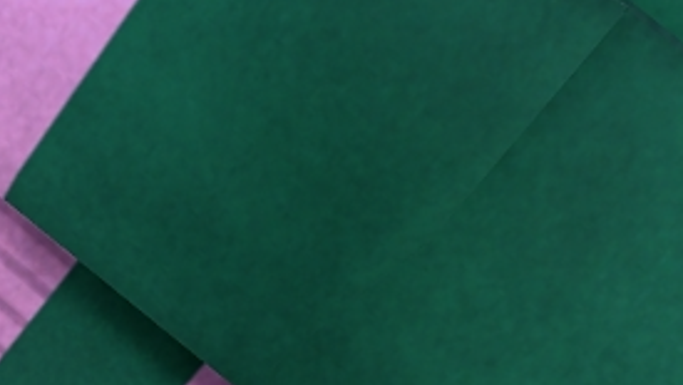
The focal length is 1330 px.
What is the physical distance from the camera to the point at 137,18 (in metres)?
0.199

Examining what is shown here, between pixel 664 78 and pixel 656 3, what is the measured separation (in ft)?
0.037

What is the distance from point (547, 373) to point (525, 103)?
0.041 metres

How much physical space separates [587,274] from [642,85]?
0.028 meters

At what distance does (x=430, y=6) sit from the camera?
0.191 m

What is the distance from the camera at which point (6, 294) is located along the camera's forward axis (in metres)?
0.228

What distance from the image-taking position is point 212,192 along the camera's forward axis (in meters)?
0.202

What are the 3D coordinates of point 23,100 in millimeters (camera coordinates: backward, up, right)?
(-204, 14, -49)

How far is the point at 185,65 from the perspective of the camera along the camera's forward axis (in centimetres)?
19.9

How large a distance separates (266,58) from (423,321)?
46mm

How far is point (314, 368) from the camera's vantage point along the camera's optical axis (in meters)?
0.206

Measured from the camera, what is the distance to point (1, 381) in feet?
0.755

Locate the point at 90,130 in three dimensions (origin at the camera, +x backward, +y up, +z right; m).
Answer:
(-0.204, 0.010, -0.039)

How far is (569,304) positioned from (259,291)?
46 millimetres

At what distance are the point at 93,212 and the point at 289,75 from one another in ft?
0.125

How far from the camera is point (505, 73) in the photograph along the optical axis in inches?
7.54

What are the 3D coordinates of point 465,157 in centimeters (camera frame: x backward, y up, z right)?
(-19.6, 0.5, 1.8)

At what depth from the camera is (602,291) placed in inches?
7.82
